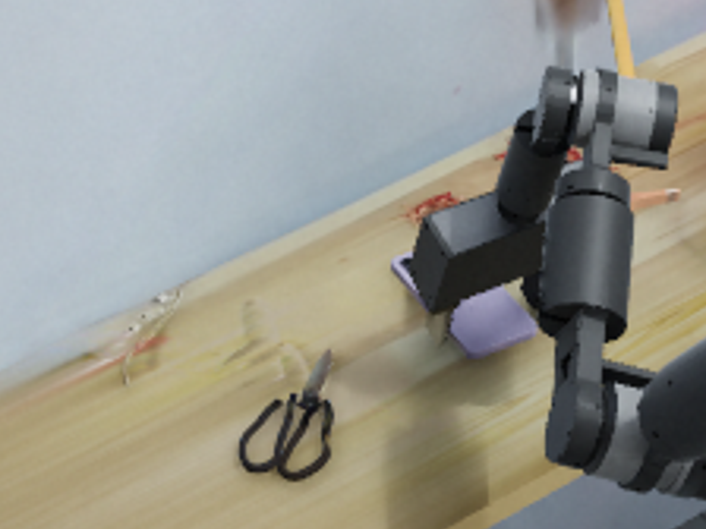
Question: Depth reading at the scissors at pixel (313, 392) (meters)?
Answer: Along the camera's viewing axis, the scissors at pixel (313, 392) are 2.33 metres out.

Question: How far away from the viewer does the spot at pixel (493, 338) sit (meters)?
Answer: The distance from the camera to the spot at pixel (493, 338) is 2.37 metres.

Question: How far off is the spot at pixel (549, 221) from whoever took this picture (meters)?
Answer: From the lens, the spot at pixel (549, 221) is about 2.07 metres away.

Question: what is distance of the spot at pixel (619, 221) to the camera
I need it in meters.
Answer: Looking through the camera, the spot at pixel (619, 221) is about 2.06 metres away.

Question: Give me the depth of the spot at pixel (553, 155). I need it in meters.
Answer: The distance between the lens and the spot at pixel (553, 155) is 2.15 metres.

Question: Give the 3D distance separating the scissors at pixel (313, 392) and the spot at pixel (553, 155). I need it in meters.
Answer: The estimated distance from the spot at pixel (553, 155) to the scissors at pixel (313, 392) is 0.32 metres.

Question: What's the camera's distance to the spot at pixel (594, 322) (meters)?
Answer: The camera's distance to the spot at pixel (594, 322) comes out to 2.02 metres.

